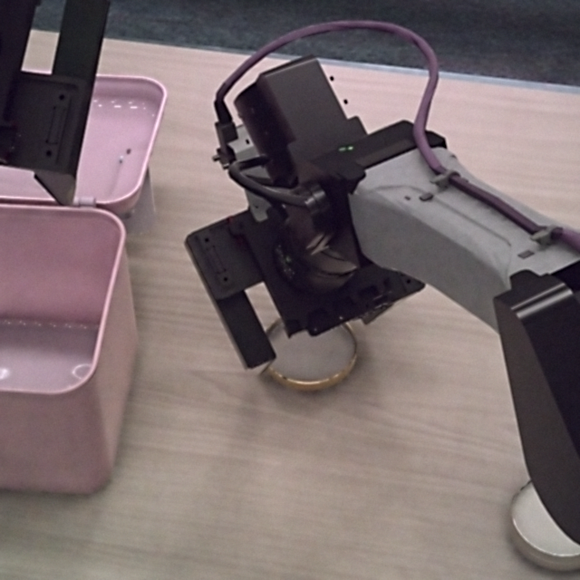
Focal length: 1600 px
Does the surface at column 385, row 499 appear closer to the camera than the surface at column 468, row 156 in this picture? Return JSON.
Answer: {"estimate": true}
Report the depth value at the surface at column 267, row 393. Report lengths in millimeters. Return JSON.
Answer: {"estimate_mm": 1154}
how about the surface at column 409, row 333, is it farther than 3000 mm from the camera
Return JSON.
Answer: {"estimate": false}
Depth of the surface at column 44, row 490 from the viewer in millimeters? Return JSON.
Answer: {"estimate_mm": 1103}
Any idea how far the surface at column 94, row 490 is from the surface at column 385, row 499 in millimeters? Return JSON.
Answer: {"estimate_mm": 201}
